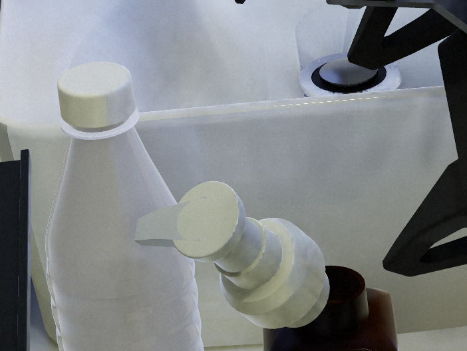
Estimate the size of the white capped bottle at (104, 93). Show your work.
True span: about 3.0 cm
Opposite edges: (59, 100), (132, 89)
Span in pixels = sqrt((132 - 59)^2 + (100 - 89)^2) = 74 px
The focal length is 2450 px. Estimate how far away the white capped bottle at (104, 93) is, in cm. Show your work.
Distance = focal length * true span / span in pixels = 2450 * 3.0 / 74 = 99.3 cm
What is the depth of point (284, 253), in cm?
99.2
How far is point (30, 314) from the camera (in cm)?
126.5
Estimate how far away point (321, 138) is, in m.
1.161
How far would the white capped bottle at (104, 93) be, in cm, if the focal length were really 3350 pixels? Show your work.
Distance = focal length * true span / span in pixels = 3350 * 3.0 / 74 = 135.8 cm
